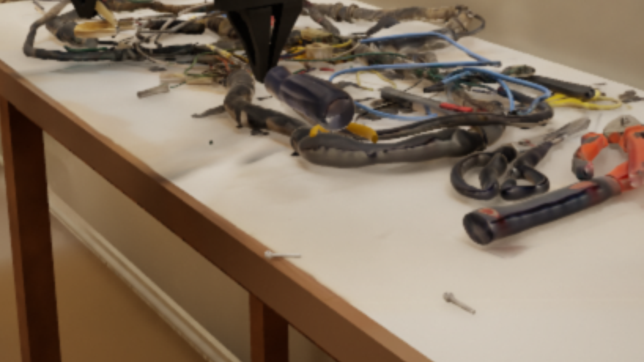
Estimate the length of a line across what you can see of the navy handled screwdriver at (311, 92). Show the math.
Actual size ~ 2.9 cm
Opposite edges: (300, 111), (320, 78)
Apparent size = sqrt((320 - 300)**2 + (111 - 78)**2) = 39 px
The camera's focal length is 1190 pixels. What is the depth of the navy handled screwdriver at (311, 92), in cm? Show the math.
Distance = focal length * actual size / apparent size = 1190 * 2.9 / 39 = 88.5 cm
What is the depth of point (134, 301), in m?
2.583
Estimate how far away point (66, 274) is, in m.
2.723
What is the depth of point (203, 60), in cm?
132.0
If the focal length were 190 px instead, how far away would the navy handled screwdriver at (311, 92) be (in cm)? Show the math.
Distance = focal length * actual size / apparent size = 190 * 2.9 / 39 = 14.1 cm
